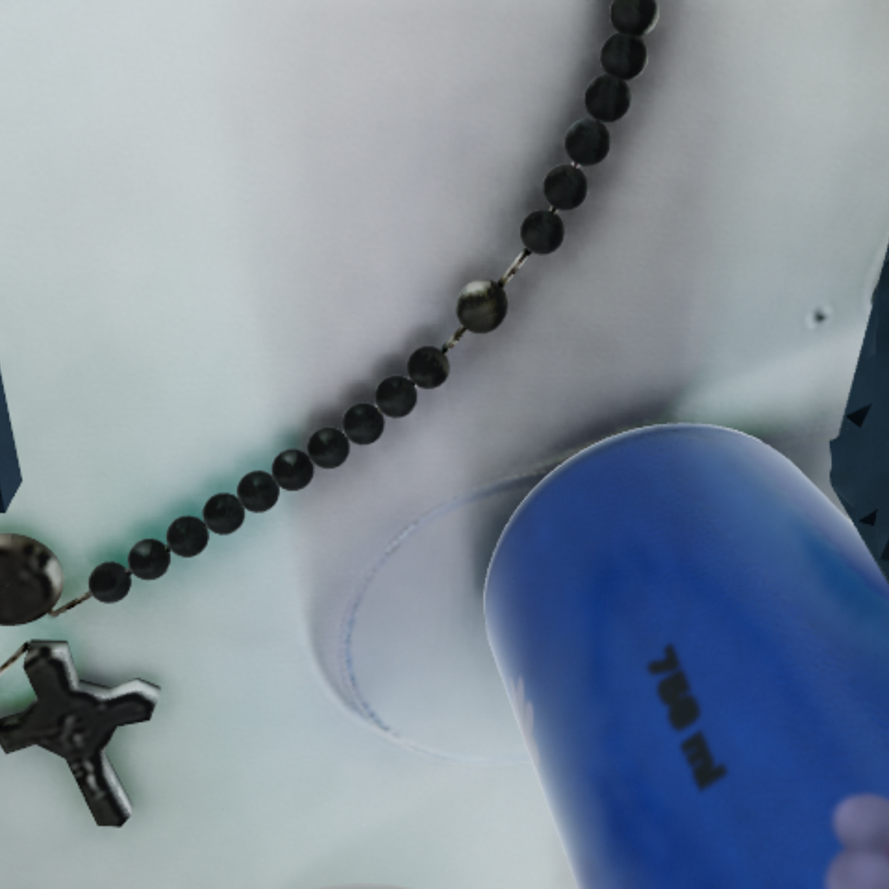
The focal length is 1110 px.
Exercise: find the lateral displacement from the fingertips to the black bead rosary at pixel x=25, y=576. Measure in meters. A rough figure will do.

0.07 meters left

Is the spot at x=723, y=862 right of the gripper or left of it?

right

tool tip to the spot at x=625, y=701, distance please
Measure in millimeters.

97 millimeters

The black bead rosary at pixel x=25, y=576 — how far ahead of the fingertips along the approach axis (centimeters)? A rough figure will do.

9 centimeters

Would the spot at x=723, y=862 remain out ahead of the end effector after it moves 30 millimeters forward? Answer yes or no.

no

